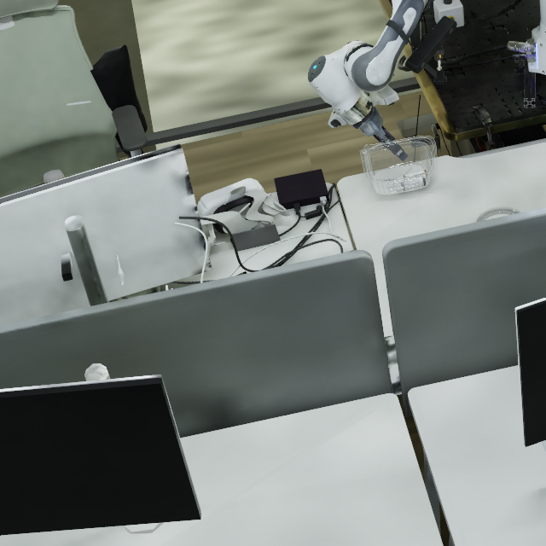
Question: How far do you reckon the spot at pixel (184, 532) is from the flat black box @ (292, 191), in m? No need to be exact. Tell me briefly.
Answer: About 1.1 meters.

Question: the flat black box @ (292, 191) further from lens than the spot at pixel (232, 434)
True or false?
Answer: true

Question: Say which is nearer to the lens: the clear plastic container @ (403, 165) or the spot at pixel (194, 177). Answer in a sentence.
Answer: The clear plastic container @ (403, 165) is in front.

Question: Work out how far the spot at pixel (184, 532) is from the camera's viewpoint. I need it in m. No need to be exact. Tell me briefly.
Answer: Looks like 2.8 meters.

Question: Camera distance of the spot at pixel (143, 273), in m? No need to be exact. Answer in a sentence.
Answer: The spot at pixel (143, 273) sits about 3.3 meters away.

